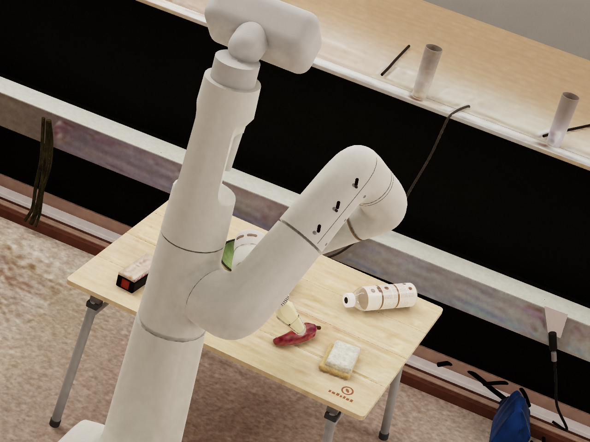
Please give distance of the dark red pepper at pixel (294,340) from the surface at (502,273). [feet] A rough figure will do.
3 ft.
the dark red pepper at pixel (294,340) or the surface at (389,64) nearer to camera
The dark red pepper at pixel (294,340).
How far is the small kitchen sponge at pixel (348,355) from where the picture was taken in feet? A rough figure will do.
12 ft.
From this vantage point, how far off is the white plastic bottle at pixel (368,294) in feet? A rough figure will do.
13 ft.
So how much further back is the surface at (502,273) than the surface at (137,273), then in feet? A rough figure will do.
2 ft.
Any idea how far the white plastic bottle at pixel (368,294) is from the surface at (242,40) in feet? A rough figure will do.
4 ft.
